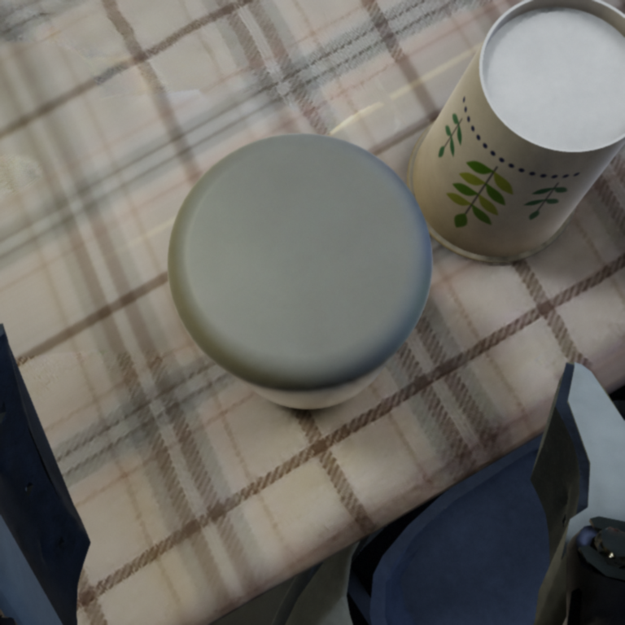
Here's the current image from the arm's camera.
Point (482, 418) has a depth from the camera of 0.243 m.
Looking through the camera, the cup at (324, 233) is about 0.152 m away.
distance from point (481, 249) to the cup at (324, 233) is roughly 0.115 m
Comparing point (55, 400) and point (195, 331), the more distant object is point (55, 400).
